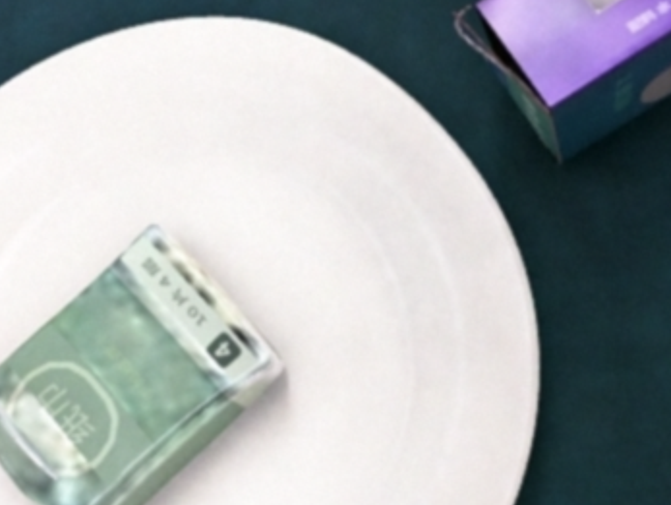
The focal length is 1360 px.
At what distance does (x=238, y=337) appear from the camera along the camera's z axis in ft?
1.226

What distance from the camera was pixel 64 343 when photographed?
0.383 metres

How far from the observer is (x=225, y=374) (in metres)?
0.372

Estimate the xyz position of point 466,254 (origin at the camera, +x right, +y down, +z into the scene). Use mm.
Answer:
(36, 1, 375)

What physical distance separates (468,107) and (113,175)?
110 millimetres

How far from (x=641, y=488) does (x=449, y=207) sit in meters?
0.093

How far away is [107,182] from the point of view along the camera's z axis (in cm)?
42.0

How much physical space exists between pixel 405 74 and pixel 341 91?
0.027m

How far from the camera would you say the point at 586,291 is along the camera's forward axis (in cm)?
38.3

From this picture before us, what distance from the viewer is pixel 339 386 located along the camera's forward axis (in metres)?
0.388

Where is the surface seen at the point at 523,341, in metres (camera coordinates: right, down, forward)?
(0.050, 0.024, 0.364)

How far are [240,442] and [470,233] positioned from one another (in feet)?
0.290

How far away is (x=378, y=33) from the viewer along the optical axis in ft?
1.379

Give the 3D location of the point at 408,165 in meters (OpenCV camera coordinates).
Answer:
(0.021, -0.025, 0.387)

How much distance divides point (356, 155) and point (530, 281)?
62 millimetres

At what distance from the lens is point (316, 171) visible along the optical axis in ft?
1.322

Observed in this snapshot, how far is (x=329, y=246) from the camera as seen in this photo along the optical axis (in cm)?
40.0

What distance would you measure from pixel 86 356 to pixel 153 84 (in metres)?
0.087
